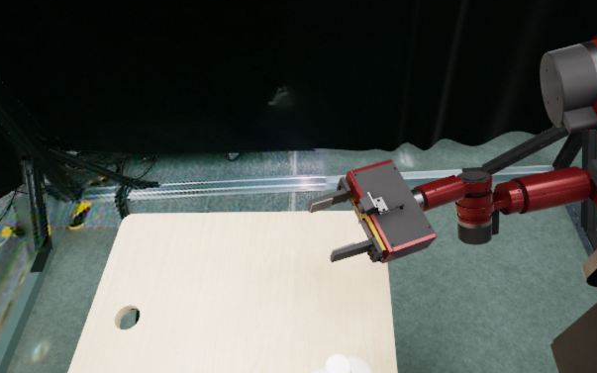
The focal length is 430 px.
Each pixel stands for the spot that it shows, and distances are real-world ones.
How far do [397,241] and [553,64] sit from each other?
0.30 meters

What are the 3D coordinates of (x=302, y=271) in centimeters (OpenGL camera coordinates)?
(0.8, -17.5, -87.1)

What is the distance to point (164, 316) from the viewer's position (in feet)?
2.75

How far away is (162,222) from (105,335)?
0.876 ft

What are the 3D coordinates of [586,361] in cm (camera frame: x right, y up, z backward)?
(30.7, -18.7, -44.8)

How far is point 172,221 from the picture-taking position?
98.0cm

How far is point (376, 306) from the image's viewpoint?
81.1 centimetres

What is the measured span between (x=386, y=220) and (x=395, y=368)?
0.29 metres

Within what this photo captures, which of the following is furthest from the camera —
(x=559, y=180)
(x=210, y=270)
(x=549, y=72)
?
(x=210, y=270)

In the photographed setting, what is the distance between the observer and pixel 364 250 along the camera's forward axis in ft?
2.11

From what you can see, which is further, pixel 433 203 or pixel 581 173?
pixel 581 173

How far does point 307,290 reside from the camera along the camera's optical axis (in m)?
0.84

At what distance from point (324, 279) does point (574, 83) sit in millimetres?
546

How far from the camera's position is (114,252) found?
94.0 cm

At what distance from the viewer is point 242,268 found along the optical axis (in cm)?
88.8

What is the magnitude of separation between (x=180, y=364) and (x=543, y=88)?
2.439ft

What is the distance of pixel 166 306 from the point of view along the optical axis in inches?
33.48

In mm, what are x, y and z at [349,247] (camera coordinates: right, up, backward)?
(76, -90, -622)

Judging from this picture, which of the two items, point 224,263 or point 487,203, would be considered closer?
point 487,203

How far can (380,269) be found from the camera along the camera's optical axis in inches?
33.78

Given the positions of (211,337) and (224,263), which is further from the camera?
(224,263)

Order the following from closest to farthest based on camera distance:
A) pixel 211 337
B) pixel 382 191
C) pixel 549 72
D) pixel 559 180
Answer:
pixel 549 72
pixel 382 191
pixel 559 180
pixel 211 337

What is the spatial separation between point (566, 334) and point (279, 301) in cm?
49.5
